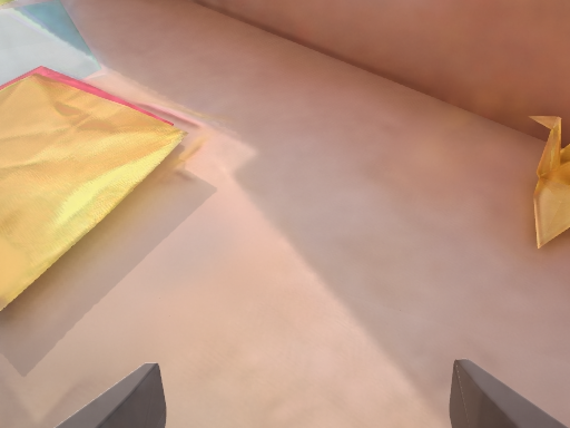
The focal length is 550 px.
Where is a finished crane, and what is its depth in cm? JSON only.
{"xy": [546, 202], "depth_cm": 32.7}
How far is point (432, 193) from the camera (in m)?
0.343
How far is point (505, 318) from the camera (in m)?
0.274
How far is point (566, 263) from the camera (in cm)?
30.3
